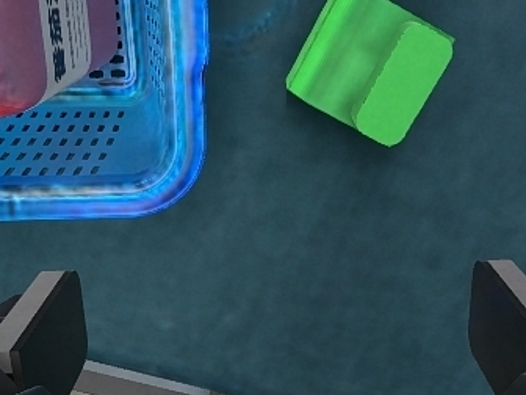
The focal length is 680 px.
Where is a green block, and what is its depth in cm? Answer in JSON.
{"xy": [390, 68], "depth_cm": 32.5}
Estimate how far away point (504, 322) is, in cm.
12.9
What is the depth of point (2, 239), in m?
0.416
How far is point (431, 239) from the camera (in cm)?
41.8
